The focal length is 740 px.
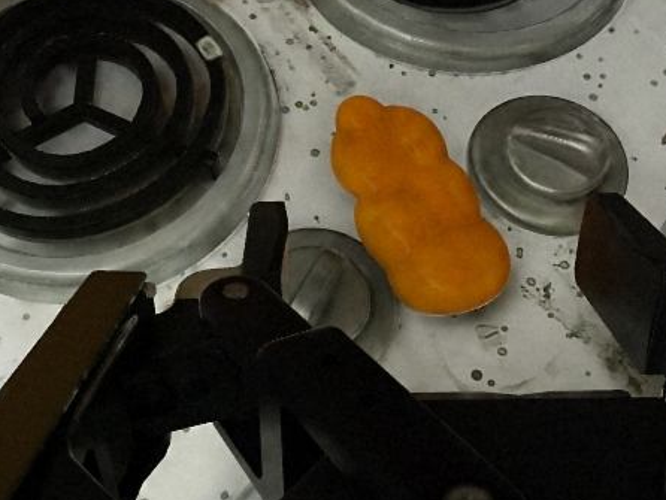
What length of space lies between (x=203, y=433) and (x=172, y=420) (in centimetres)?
10.7

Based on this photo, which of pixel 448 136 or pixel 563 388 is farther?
pixel 448 136

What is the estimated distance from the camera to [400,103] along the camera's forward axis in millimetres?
271

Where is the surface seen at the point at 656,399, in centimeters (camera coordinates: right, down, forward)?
(4.2, 1.9, 10.0)

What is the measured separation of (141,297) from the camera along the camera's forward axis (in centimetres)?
11.3

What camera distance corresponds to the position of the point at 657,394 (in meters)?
0.230

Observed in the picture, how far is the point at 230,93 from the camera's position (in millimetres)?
264

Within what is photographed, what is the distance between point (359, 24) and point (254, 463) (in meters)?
0.199

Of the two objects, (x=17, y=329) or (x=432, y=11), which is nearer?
(x=17, y=329)

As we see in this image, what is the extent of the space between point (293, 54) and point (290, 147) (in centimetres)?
4.1

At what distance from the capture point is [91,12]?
0.262 meters

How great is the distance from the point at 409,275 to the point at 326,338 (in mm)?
124

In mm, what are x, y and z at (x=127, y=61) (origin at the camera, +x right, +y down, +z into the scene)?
(-72, -66, 258)

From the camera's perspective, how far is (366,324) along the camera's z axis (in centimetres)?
23.2

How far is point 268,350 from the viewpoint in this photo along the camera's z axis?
98 mm

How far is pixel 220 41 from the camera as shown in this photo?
269 mm

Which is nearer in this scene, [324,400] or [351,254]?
[324,400]

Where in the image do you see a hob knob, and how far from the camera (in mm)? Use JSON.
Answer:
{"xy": [572, 169], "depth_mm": 247}
